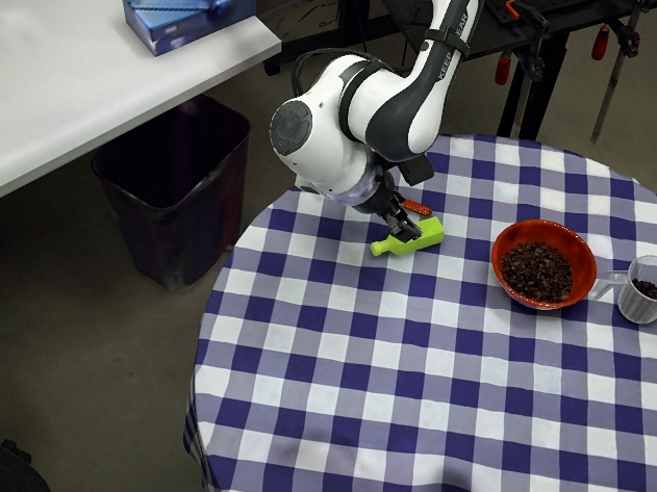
- the waste bin at 181,170 camera distance: 2.32m
- proximity winner point 289,155 vs point 313,400: point 289,155
- more remote of point 457,215 and point 221,437: point 457,215
- depth at the red bowl at 563,235: 1.45m
- point 263,452 depth (from camera): 1.27m
- Distance (the waste bin at 181,170, point 221,437): 1.16m
- depth of point 270,359: 1.36m
- point 553,343 depth from viewpoint: 1.39m
